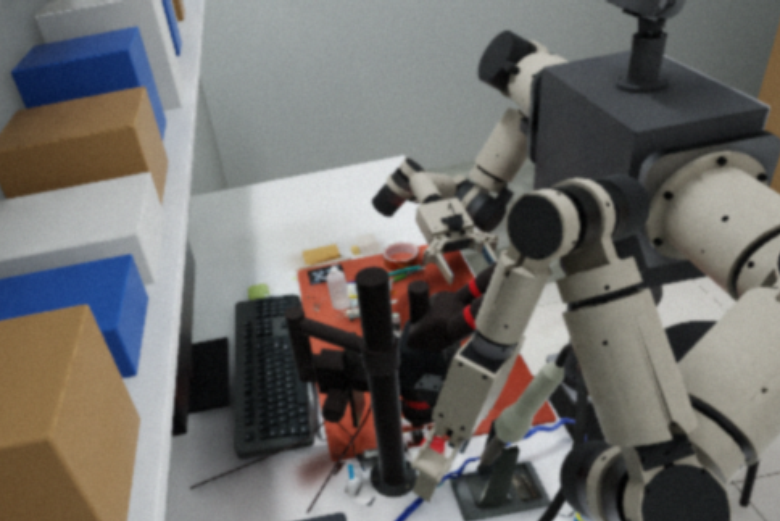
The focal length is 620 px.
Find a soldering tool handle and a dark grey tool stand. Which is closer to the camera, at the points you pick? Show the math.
Soldering tool handle: pixel (508, 428), depth ≈ 89.1 cm
Dark grey tool stand: pixel (481, 487), depth ≈ 100.4 cm
Compare the depths: 89.1 < 100.4
Closer: soldering tool handle
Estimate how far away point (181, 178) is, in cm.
76.8
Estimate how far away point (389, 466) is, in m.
1.018
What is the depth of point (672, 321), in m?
2.318
